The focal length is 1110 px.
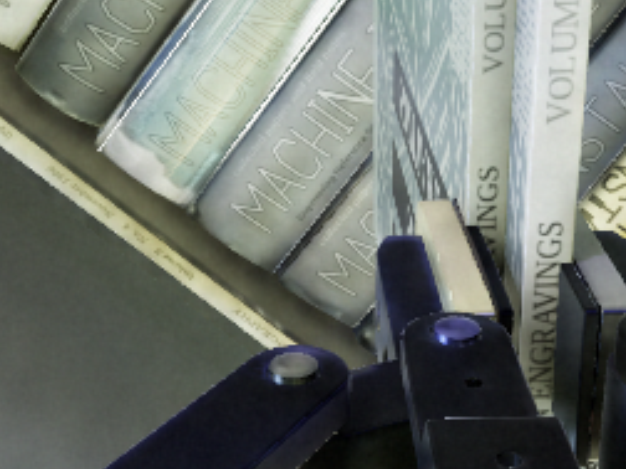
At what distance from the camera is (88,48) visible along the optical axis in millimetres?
386

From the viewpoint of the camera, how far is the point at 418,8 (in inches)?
7.80

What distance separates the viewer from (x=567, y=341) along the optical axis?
0.138 metres

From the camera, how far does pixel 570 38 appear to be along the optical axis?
0.418 feet

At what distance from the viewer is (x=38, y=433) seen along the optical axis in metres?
0.433

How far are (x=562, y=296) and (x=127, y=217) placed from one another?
26.3 centimetres

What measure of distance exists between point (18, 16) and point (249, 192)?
0.104 metres

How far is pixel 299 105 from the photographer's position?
40.1cm

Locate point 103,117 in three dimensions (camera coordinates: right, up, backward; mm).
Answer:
(-77, 43, -405)

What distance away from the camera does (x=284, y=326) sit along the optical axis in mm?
414

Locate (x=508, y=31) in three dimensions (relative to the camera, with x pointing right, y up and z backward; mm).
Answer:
(25, 26, -140)

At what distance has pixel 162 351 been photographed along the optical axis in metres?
0.559

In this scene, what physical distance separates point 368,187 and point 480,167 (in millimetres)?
274

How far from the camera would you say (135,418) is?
19.43 inches

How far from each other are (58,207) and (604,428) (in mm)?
494

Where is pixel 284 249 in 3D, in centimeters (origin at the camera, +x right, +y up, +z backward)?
(-1.1, -0.6, -42.8)
